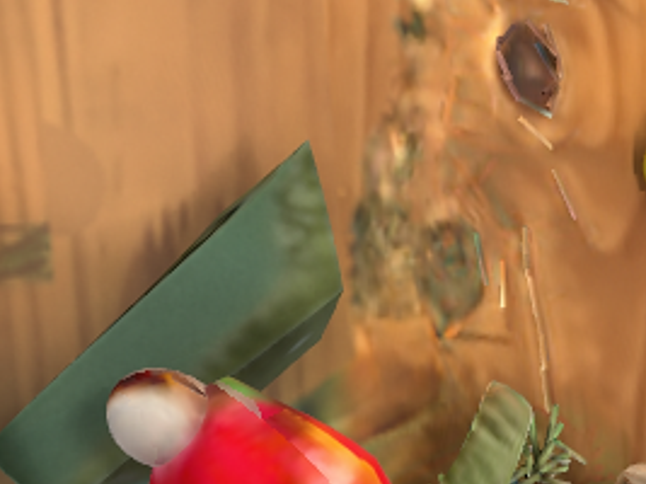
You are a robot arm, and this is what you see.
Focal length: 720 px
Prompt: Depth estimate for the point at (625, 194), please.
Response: 218 millimeters.

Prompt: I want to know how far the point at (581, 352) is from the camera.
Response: 212 millimeters.

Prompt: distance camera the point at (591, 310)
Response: 214 millimeters.

